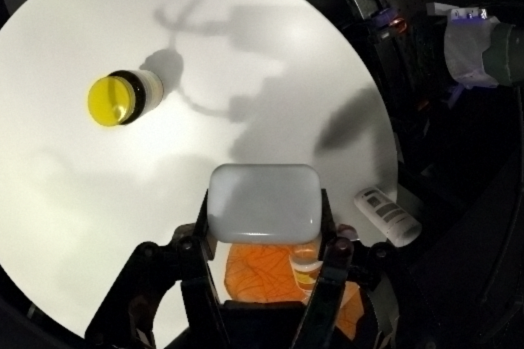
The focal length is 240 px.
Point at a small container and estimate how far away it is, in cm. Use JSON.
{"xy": [235, 198], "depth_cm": 11.2}
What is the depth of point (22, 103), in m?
0.204
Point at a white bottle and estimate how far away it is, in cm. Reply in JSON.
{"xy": [383, 211], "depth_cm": 30.7}
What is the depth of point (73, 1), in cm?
18.5
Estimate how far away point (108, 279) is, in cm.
32.6
